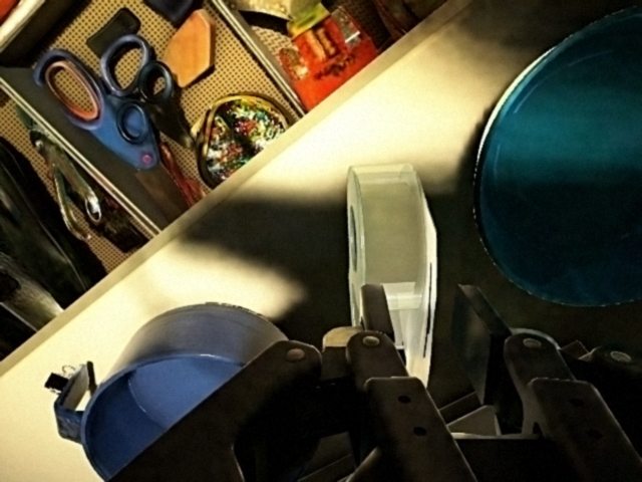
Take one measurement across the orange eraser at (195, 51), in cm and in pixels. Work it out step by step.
Physical span ≈ 3.4 cm
Edge pixels: (176, 32), (210, 66)
Apparent span = √((210 − 176)² + (66 − 32)²) = 48 px
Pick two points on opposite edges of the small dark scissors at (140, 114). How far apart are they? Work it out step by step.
Physical span ≈ 4.8 cm
Edge pixels: (116, 123), (174, 103)
Apparent span = √((174 − 116)² + (123 − 103)²) = 61 px
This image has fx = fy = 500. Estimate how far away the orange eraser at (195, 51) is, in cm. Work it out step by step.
Distance from the camera = focal length × physical span / apparent span = 500 × 3.4 / 48 = 35.4 cm
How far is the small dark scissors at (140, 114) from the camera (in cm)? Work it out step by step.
Distance from the camera = focal length × physical span / apparent span = 500 × 4.8 / 61 = 39.3 cm
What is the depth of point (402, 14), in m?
0.334
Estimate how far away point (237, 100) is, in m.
0.380
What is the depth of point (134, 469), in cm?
8.3
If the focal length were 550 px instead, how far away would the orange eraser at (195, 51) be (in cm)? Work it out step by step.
Distance from the camera = focal length × physical span / apparent span = 550 × 3.4 / 48 = 39.0 cm
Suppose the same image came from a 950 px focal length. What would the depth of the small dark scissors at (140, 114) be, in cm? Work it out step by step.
Distance from the camera = focal length × physical span / apparent span = 950 × 4.8 / 61 = 74.8 cm
